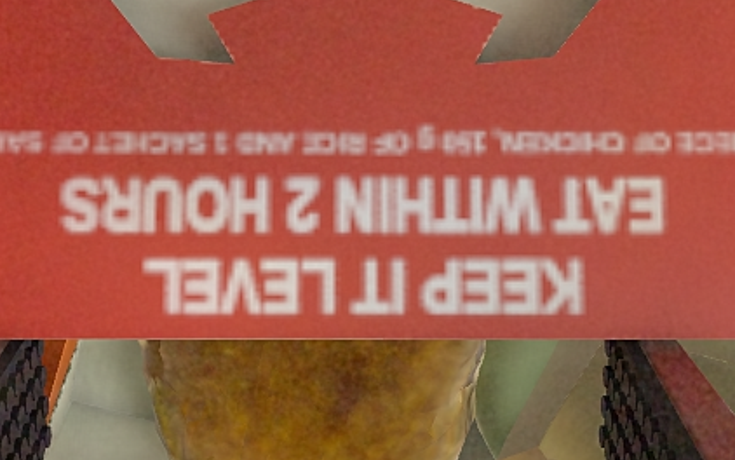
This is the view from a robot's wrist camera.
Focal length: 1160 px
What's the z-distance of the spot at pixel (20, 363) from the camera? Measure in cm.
15.7 cm
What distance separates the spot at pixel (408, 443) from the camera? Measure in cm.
25.4 cm
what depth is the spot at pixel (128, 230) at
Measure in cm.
15.7 cm
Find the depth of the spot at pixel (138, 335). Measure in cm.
15.7 cm
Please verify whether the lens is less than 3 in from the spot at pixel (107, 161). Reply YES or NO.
NO
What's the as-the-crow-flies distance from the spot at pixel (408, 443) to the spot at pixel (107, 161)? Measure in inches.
4.7 in
